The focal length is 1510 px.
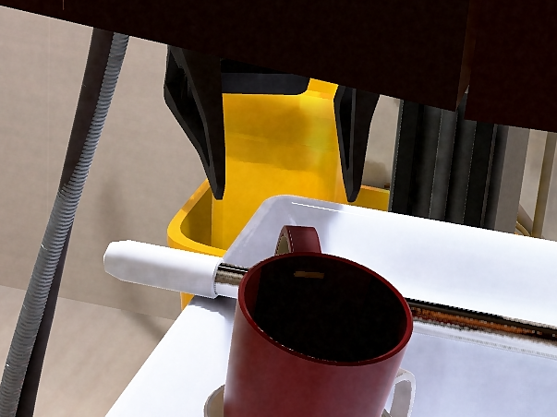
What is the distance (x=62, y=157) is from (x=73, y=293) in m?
0.251

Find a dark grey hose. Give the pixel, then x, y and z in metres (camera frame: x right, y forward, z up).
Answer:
(91,77), at (-0.089, 0.723, 0.063)

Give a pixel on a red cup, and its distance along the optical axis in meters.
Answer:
[295, 374], 0.601 meters

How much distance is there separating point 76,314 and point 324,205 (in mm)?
1588

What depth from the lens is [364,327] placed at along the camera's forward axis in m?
0.665

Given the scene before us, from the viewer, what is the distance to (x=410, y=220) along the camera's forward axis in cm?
100.8

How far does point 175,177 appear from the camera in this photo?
96.59 inches

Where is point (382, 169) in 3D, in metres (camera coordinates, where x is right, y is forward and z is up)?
(0.162, 2.350, 0.061)

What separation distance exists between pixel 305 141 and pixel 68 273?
0.681 meters

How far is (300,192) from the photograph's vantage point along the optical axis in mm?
2096

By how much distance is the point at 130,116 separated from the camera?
2433mm

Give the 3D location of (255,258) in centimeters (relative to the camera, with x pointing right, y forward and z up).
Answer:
(-1.4, 94.6, -3.1)

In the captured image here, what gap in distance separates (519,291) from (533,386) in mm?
66

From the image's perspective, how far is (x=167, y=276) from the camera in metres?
0.882

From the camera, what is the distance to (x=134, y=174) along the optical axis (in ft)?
8.111

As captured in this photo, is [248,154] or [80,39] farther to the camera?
[80,39]

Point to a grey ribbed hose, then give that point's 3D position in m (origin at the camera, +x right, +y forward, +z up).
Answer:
(12,390), at (-0.142, 0.808, -0.098)

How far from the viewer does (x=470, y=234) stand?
39.21 inches

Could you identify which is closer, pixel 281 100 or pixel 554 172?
pixel 281 100

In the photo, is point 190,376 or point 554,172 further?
point 554,172
